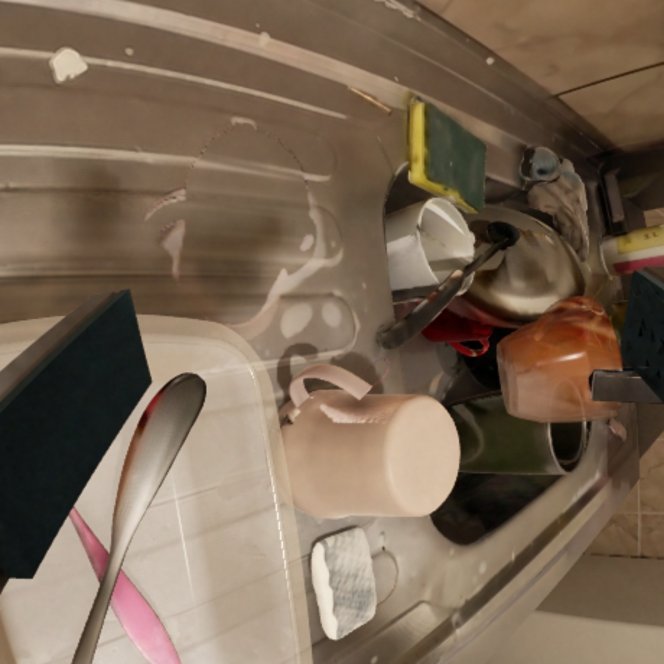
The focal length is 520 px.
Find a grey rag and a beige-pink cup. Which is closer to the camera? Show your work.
Grey rag: at (573, 221), depth ~ 59.9 cm
Beige-pink cup: at (413, 475), depth ~ 26.4 cm
Comparison: 26.4 < 59.9
Closer to the camera: beige-pink cup
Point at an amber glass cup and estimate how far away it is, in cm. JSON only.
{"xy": [563, 334], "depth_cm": 34.3}
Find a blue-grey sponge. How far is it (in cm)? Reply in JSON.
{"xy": [334, 565], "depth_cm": 32.7}
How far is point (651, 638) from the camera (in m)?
1.50
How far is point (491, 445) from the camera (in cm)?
53.2
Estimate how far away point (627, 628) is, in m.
1.57
